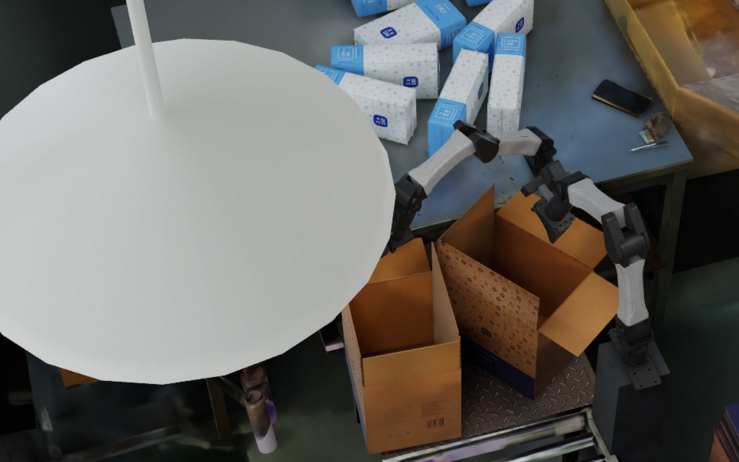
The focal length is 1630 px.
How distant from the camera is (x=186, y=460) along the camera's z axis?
497.7 centimetres

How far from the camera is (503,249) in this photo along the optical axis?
460.1cm

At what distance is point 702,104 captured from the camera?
4.730 metres

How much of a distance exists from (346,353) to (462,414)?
36.1 cm

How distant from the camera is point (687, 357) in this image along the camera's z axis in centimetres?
514.0

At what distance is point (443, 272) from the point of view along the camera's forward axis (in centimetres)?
438.2

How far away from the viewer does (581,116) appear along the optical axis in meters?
4.749

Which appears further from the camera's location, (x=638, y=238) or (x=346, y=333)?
(x=346, y=333)

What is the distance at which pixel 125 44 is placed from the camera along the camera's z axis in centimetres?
503.3

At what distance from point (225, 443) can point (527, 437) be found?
1.041 m

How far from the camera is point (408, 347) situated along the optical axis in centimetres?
462.8

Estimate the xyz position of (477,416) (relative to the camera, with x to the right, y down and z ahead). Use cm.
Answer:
(29.7, 51.0, 447.7)

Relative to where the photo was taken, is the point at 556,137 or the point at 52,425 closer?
the point at 556,137

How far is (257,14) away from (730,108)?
4.853ft

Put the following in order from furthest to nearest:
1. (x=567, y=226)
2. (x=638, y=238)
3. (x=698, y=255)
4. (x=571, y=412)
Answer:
(x=698, y=255) > (x=571, y=412) > (x=567, y=226) > (x=638, y=238)

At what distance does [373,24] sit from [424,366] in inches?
49.19

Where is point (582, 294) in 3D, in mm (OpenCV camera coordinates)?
(566, 170, 4328)

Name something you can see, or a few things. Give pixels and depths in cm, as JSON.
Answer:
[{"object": "black phone", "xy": [603, 94], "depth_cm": 478.5}, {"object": "infeed roller", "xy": [537, 453], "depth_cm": 439.3}]
